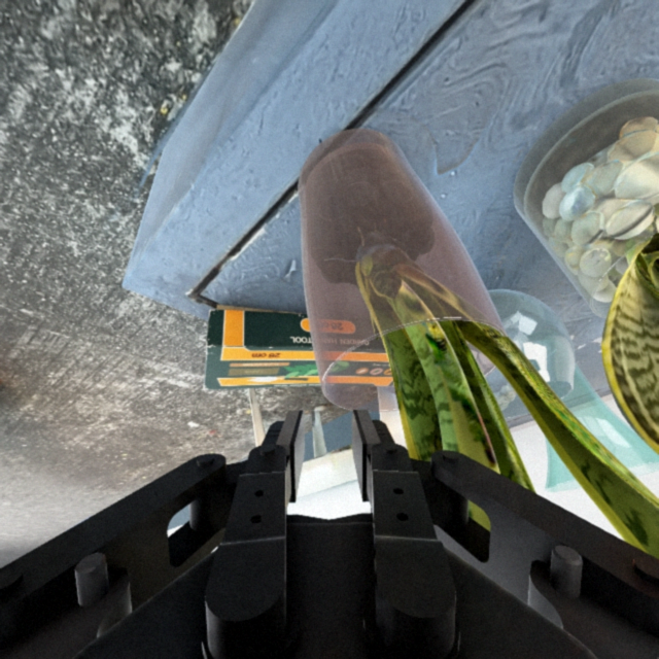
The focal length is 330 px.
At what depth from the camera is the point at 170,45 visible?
1.416 feet

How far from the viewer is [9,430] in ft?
3.935

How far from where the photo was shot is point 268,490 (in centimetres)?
8.0

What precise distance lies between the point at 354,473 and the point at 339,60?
822mm

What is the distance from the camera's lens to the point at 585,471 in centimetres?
15.4

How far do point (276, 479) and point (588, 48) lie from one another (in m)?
0.347

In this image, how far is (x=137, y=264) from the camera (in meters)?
0.337

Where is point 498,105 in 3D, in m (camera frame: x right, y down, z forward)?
(0.133, -0.176, 0.261)

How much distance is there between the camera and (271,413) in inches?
55.10

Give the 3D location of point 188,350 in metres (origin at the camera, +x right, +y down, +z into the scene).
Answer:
(-0.409, 0.062, 0.970)

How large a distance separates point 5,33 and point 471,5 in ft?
1.776

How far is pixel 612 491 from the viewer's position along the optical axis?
148mm

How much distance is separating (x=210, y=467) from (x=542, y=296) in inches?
20.43

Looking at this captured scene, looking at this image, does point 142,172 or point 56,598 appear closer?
point 56,598

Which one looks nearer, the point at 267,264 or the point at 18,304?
the point at 267,264

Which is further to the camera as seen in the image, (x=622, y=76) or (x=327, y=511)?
(x=327, y=511)

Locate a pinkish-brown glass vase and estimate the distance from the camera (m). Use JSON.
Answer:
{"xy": [358, 279], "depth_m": 0.167}

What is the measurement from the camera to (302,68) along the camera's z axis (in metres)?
0.224
